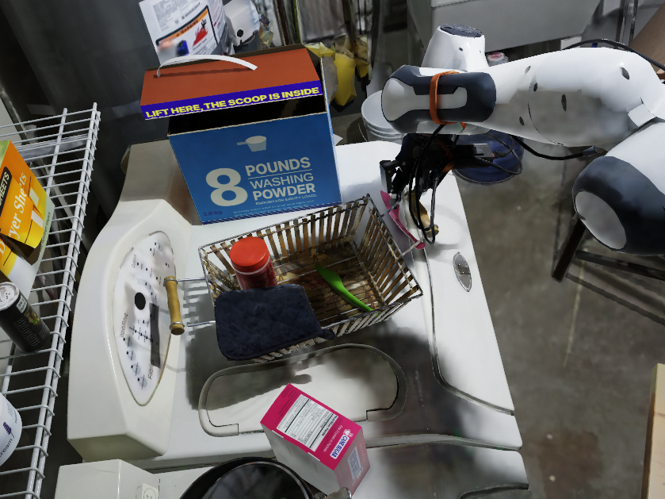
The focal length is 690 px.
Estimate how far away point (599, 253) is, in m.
2.356
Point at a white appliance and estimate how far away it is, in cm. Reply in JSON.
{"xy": [449, 267], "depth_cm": 129.3}
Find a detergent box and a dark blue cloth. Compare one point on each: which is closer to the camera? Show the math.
Detergent box: pixel (230, 135), depth ≈ 122.1 cm
Dark blue cloth: pixel (270, 312), depth ≈ 108.6 cm
Compare the depths: 108.6 < 122.1
Answer: dark blue cloth
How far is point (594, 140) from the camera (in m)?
0.729
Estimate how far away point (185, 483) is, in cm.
102.7
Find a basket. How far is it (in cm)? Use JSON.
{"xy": [364, 276], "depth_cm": 124.0}
